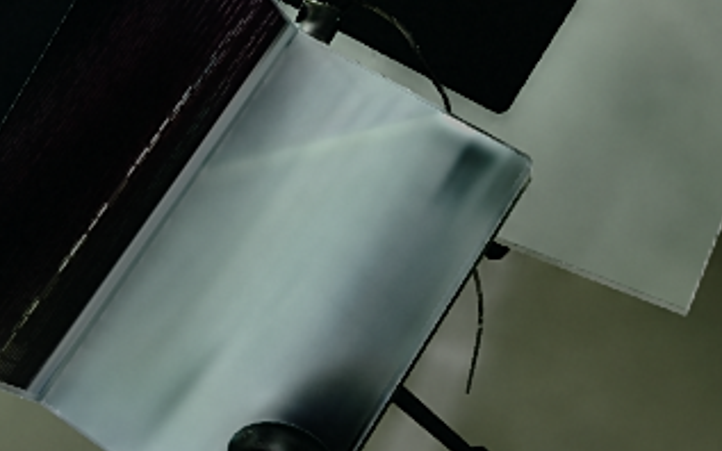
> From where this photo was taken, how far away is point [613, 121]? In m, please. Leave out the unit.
1.032
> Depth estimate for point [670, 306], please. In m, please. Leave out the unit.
0.984
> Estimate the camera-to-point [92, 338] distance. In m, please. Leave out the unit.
0.943
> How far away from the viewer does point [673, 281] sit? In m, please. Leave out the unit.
0.982
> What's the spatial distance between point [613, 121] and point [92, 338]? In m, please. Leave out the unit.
0.472
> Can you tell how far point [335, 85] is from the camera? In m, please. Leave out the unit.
0.957
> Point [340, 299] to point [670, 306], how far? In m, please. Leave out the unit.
0.285
